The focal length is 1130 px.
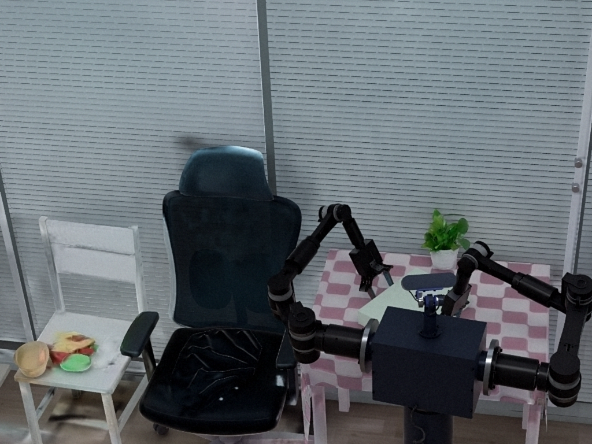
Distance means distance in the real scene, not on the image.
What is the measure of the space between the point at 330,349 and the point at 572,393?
720mm

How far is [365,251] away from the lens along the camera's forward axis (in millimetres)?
3891

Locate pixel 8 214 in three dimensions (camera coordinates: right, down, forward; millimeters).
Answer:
(-1146, -31, 4485)

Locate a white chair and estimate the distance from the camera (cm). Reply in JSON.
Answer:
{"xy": [75, 259], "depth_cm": 438.2}

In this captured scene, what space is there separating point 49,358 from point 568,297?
2039 mm

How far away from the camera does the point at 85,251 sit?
14.236 ft

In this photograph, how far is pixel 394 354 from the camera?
3271mm

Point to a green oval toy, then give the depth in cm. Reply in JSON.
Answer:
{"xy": [70, 360], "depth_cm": 421.8}

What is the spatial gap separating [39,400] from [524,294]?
7.583 ft

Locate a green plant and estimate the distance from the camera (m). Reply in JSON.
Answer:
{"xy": [443, 260], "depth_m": 4.077}

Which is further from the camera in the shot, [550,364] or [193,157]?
[193,157]

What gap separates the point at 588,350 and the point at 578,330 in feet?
3.95

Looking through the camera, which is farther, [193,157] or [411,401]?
[193,157]

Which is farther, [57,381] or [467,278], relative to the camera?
[57,381]

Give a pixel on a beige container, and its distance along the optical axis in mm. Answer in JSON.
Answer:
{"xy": [33, 359], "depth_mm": 4309}

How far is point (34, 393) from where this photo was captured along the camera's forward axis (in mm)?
4834

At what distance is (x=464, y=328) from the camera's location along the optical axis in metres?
3.30

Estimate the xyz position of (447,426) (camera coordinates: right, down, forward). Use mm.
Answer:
(460, 624, 3428)

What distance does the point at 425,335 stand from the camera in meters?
3.28

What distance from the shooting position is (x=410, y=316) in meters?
3.37

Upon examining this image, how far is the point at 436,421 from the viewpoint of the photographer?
3.39m
